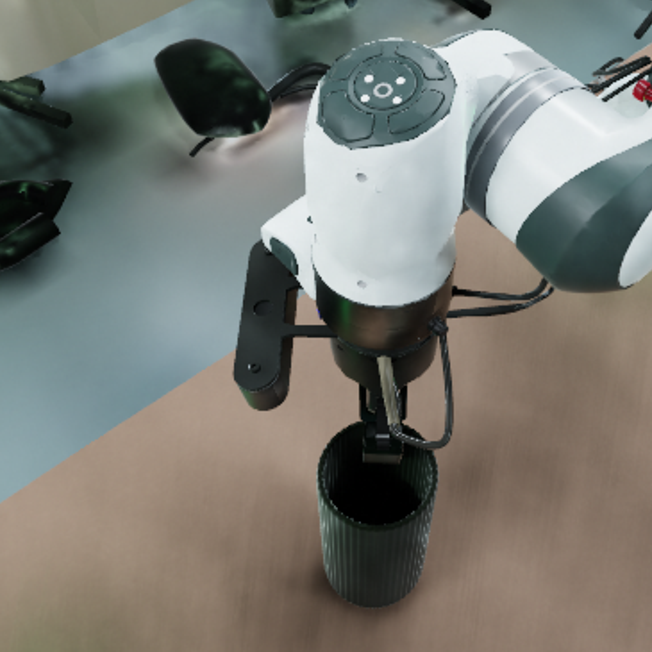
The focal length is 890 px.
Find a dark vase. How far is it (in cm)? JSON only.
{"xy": [386, 499], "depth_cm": 83.4}
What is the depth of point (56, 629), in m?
0.78
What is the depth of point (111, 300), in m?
1.86
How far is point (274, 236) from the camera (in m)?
0.57
